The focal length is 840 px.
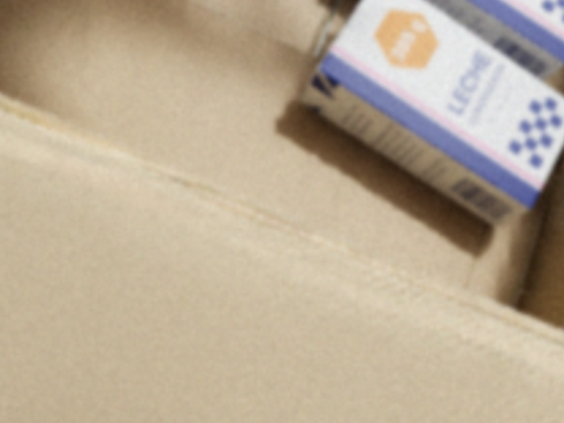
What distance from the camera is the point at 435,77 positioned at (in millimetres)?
384

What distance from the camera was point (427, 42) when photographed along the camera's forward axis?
0.387 metres

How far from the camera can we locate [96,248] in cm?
16.2

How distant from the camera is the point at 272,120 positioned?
0.405m

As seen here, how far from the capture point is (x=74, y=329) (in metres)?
0.160

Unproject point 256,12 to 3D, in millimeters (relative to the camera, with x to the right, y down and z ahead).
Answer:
(-11, -96, 421)

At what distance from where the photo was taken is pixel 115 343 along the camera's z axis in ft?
0.526

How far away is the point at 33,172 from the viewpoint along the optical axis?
6.38 inches

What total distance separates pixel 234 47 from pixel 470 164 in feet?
0.410

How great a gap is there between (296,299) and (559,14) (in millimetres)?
298

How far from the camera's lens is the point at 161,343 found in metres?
0.161

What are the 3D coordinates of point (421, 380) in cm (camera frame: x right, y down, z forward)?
(2.9, 3.5, 16.7)
